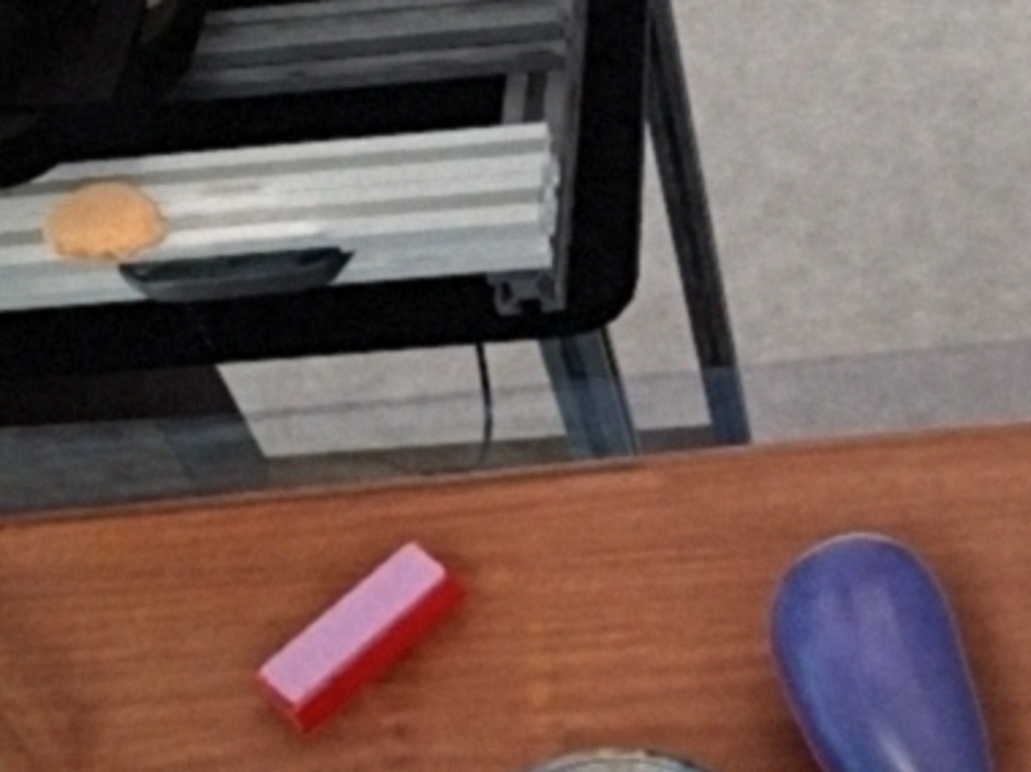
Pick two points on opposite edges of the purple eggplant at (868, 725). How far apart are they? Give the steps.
Physical span: about 3.5 cm
Edges: (808, 746), (973, 691)
Apparent span = sqrt((973 - 808)^2 + (746 - 691)^2) = 174 px
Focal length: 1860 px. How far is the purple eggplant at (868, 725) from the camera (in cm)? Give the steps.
Distance from the camera = focal length * physical span / apparent span = 1860 * 3.5 / 174 = 37.4 cm
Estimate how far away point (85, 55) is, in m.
0.526
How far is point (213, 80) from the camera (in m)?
0.570
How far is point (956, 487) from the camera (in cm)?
44.0
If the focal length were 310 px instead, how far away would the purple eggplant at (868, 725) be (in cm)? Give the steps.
Distance from the camera = focal length * physical span / apparent span = 310 * 3.5 / 174 = 6.2 cm
